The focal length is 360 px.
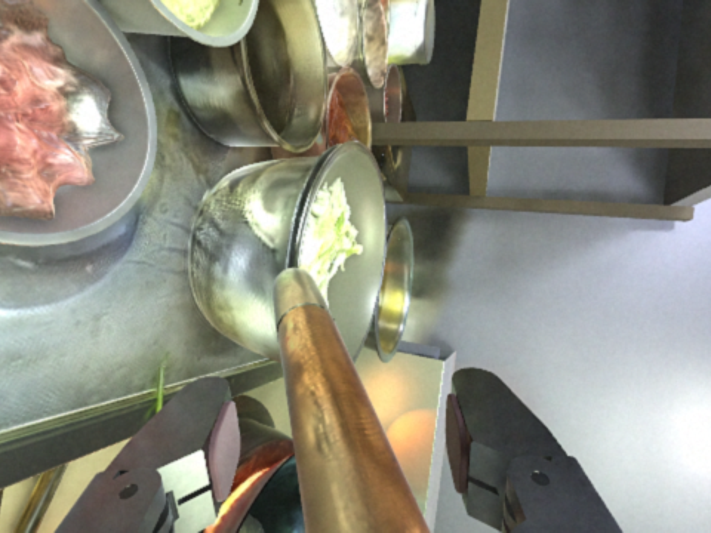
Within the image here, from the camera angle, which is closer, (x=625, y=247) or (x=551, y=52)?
(x=625, y=247)

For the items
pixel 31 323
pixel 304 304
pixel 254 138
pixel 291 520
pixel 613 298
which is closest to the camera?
pixel 304 304

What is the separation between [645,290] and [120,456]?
3.646ft

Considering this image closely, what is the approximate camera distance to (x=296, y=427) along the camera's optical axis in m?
0.128

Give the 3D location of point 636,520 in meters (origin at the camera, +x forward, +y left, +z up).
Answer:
(0.859, -0.670, -0.605)

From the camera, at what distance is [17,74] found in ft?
0.730

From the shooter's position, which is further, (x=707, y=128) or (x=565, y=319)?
(x=565, y=319)

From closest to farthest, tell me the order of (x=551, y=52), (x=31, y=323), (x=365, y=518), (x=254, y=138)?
(x=365, y=518) < (x=31, y=323) < (x=254, y=138) < (x=551, y=52)

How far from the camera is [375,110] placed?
2.242 feet

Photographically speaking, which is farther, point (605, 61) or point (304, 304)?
point (605, 61)

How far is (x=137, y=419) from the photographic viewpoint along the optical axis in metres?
0.354

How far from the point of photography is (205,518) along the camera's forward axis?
5.12 inches

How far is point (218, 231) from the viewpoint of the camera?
14.65 inches

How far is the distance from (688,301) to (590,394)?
320 millimetres

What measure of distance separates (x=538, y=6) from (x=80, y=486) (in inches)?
55.85

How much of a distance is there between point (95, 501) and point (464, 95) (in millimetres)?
1204

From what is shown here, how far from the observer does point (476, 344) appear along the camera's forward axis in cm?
100.7

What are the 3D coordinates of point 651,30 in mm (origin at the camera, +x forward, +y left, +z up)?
(942, -774, 618)

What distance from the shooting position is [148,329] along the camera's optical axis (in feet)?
1.208

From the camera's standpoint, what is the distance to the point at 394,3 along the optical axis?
752 mm

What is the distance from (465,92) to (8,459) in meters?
1.201

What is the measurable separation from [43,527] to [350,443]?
38.5 cm

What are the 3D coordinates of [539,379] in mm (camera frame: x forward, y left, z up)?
(949, -487, -298)
